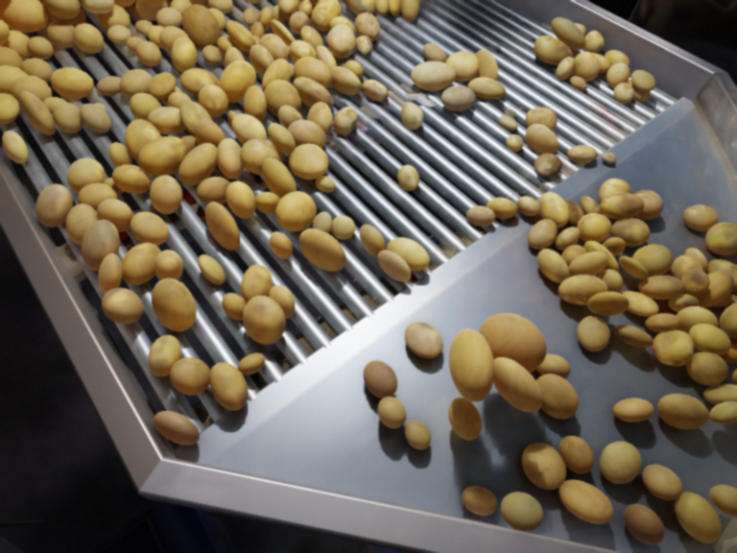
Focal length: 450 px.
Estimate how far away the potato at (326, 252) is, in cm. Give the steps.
Physical span ≈ 6.2 cm
Edge pixels: (300, 235), (344, 264)
Span in the image = √((344 − 300)² + (264 − 235)²) = 53 px
Depth = focal length × physical span ÷ span in the image = 450 × 6.2 ÷ 53 = 52.6 cm
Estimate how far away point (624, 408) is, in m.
0.463
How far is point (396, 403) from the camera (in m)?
0.430
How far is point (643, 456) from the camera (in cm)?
46.7
